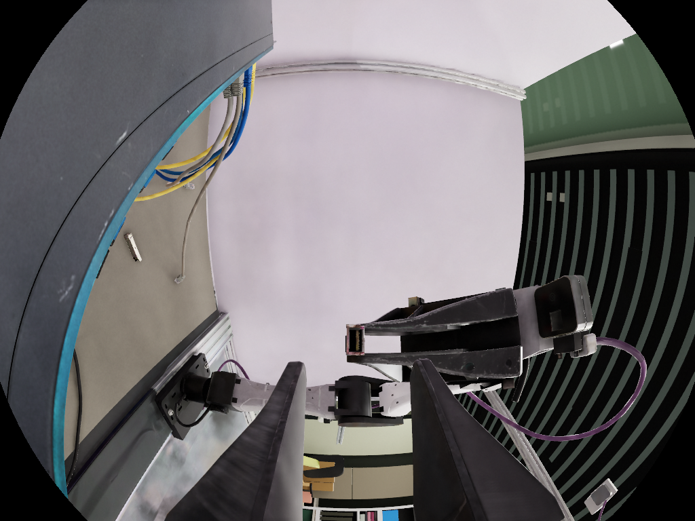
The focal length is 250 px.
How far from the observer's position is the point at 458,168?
0.638 metres

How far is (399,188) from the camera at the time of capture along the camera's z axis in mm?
655

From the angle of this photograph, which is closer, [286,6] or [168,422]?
[286,6]

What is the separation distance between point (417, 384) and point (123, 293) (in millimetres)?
469

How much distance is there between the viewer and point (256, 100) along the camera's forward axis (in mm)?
594

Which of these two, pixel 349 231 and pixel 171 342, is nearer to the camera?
pixel 171 342

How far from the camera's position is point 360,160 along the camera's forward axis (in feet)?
2.094

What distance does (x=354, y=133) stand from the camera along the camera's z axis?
620mm

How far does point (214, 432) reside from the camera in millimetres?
550

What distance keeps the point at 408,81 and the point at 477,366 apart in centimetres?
72.9

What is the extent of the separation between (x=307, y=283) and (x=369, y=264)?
0.186m

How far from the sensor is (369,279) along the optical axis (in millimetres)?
716

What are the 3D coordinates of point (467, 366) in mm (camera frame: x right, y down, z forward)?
(79, 70, 145)

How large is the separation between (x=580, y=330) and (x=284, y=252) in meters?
0.677

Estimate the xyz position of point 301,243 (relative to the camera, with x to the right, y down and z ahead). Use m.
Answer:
(-0.127, -0.048, 0.692)

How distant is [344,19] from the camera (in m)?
0.364

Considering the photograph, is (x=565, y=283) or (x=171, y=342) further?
(x=171, y=342)
